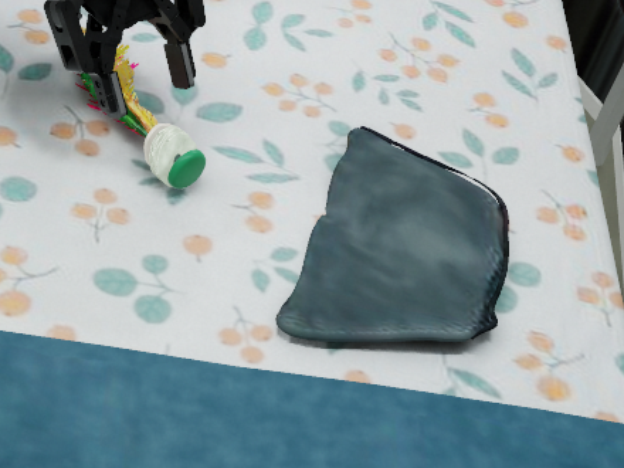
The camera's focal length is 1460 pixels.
[request] what is distance of the feathered toy located at (160, 148) to the camera
[reply] 118.5 centimeters
[request] From the camera, how far is the dark grey pouch located at (447, 270)?
[reply] 119.2 centimeters
[request] The surface at (386, 121): less than 200 centimeters from camera? Return a boolean.
[reply] true
[request] For the log: distance between the dark grey pouch located at (447, 270) and the surface at (545, 278)?
[reply] 9.3 centimeters
[request] What is the distance between the camera and the surface at (480, 341)?
[reply] 116.4 centimeters
[request] If I'm looking through this camera, how far away is the surface at (95, 81)?
[reply] 115.4 centimeters
[request] Estimate the distance that separates the surface at (158, 213) and the feathered toy located at (160, 148).
[reply] 5.3 centimeters
[request] quick check: the surface at (545, 278) or the surface at (63, 368) closer to cam?
[reply] the surface at (63, 368)
